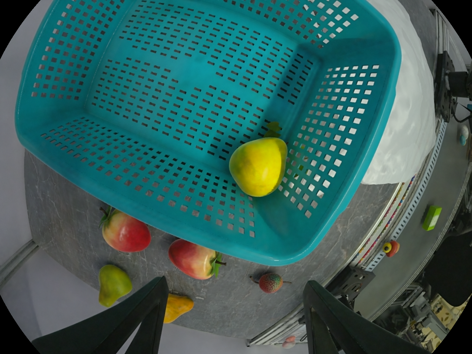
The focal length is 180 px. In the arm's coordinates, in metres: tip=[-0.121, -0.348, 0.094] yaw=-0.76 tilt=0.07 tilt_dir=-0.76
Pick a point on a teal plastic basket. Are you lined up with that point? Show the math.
Teal plastic basket: pixel (358, 44)
Going straight down, the gripper lands at: (228, 189)
Offset right in the picture ≈ 0.130 m
Offset up in the picture ≈ 0.187 m
Picture right, in the arm's axes = (cos(yaw), sin(yaw)) = (cos(-0.76), sin(-0.76)) = (0.725, -0.689)
Picture up, in the arm's axes = (-sin(yaw), cos(yaw)) = (0.689, 0.725)
Move = offset right × picture right + offset up × picture up = 0.130 × (0.725, -0.689) + 0.187 × (0.689, 0.725) = (0.223, 0.046) m
Goal = tip + move = (-0.121, -0.348) + (0.223, 0.046) = (0.102, -0.302) m
Distance to move = √(0.223² + 0.046²) = 0.228 m
Lined up (within 0.02 m)? 0.228 ≥ 0.02, so no
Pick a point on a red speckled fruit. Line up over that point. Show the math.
Red speckled fruit: pixel (270, 279)
Going straight down, the gripper lands at: (228, 189)
Offset right in the picture ≈ 0.069 m
Offset up in the picture ≈ -0.148 m
Picture right, in the arm's axes = (cos(yaw), sin(yaw)) = (cos(-0.76), sin(-0.76)) = (0.725, -0.689)
Picture up, in the arm's axes = (-sin(yaw), cos(yaw)) = (0.689, 0.725)
Move = offset right × picture right + offset up × picture up = 0.069 × (0.725, -0.689) + (-0.148) × (0.689, 0.725) = (-0.052, -0.155) m
Goal = tip + move = (-0.121, -0.348) + (-0.052, -0.155) = (-0.173, -0.503) m
Distance to move = √((-0.052)² + (-0.155)²) = 0.163 m
Already lined up (within 0.02 m)? 0.163 ≥ 0.02, so no
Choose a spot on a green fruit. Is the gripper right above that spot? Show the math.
Green fruit: pixel (112, 286)
Going straight down, the gripper lands at: (228, 189)
Offset right in the picture ≈ -0.206 m
Offset up in the picture ≈ -0.175 m
Picture right, in the arm's axes = (cos(yaw), sin(yaw)) = (cos(-0.76), sin(-0.76)) = (0.725, -0.689)
Picture up, in the arm's axes = (-sin(yaw), cos(yaw)) = (0.689, 0.725)
Move = offset right × picture right + offset up × picture up = -0.206 × (0.725, -0.689) + (-0.175) × (0.689, 0.725) = (-0.270, 0.015) m
Goal = tip + move = (-0.121, -0.348) + (-0.270, 0.015) = (-0.391, -0.333) m
Distance to move = √((-0.270)² + 0.015²) = 0.270 m
Lined up (within 0.02 m)? 0.270 ≥ 0.02, so no
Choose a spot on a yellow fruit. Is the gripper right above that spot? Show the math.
Yellow fruit: pixel (260, 177)
Going straight down, the gripper lands at: (228, 189)
Offset right in the picture ≈ 0.029 m
Offset up in the picture ≈ 0.037 m
Picture right, in the arm's axes = (cos(yaw), sin(yaw)) = (cos(-0.76), sin(-0.76)) = (0.725, -0.689)
Picture up, in the arm's axes = (-sin(yaw), cos(yaw)) = (0.689, 0.725)
Move = offset right × picture right + offset up × picture up = 0.029 × (0.725, -0.689) + 0.037 × (0.689, 0.725) = (0.047, 0.007) m
Goal = tip + move = (-0.121, -0.348) + (0.047, 0.007) = (-0.074, -0.341) m
Distance to move = √(0.047² + 0.007²) = 0.048 m
Lined up (within 0.02 m)? 0.048 ≥ 0.02, so no
